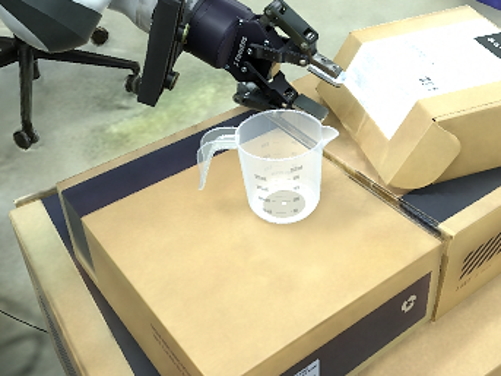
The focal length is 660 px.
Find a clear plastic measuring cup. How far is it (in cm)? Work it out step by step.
Position in the image: (295, 163)
Edges: (201, 141), (321, 177)
Apparent size = sqrt((321 - 201)**2 + (177 - 141)**2) = 125 px
Real size ~ 11.7 cm
Depth = focal length * real size / apparent size = 660 * 11.7 / 125 = 61.8 cm
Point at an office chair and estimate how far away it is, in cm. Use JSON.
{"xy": [10, 53], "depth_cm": 209.0}
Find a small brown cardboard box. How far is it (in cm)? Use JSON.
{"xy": [440, 110], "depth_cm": 62.2}
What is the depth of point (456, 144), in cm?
62.0
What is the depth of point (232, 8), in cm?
68.4
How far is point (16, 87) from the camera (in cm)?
223.0
